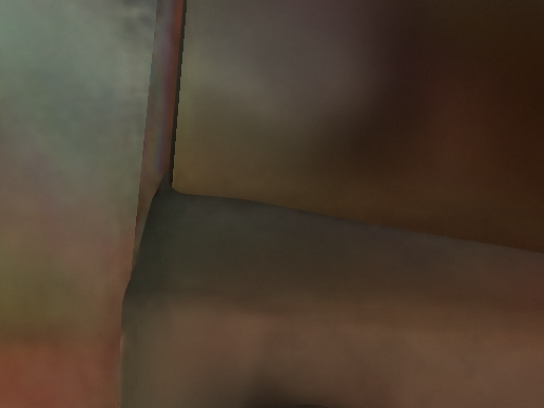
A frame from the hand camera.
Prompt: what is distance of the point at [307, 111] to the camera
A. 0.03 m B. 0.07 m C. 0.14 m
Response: C. 0.14 m

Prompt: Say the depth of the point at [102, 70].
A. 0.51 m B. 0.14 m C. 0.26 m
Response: B. 0.14 m

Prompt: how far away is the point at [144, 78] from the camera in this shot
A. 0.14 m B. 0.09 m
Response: A. 0.14 m

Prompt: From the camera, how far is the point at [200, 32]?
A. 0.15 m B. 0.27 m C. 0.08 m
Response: A. 0.15 m

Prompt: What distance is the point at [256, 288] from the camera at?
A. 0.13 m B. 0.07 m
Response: A. 0.13 m

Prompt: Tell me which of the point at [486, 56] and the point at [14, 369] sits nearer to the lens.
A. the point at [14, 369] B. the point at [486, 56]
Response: A. the point at [14, 369]

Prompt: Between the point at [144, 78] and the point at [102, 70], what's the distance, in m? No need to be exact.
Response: 0.01 m.

